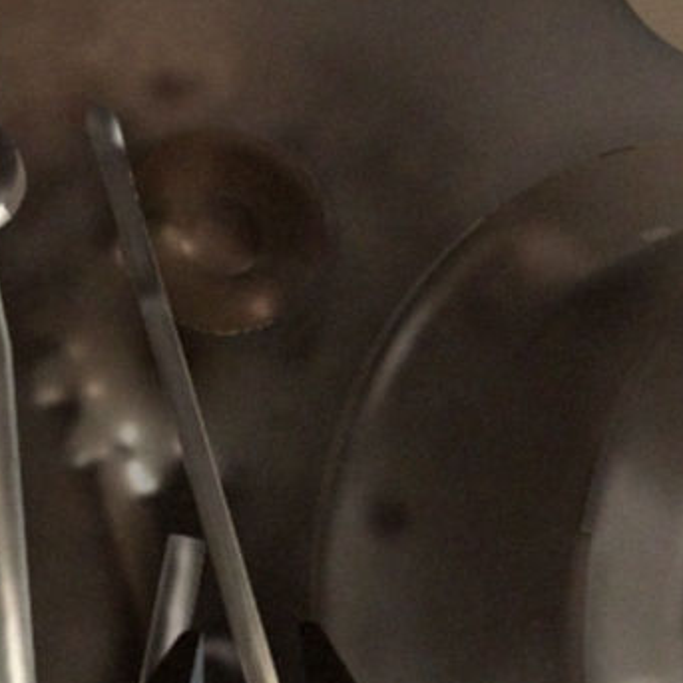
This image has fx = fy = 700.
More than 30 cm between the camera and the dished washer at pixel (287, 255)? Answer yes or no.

no

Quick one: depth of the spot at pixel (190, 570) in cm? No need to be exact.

14

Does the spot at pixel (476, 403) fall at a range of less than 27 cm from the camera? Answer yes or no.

yes

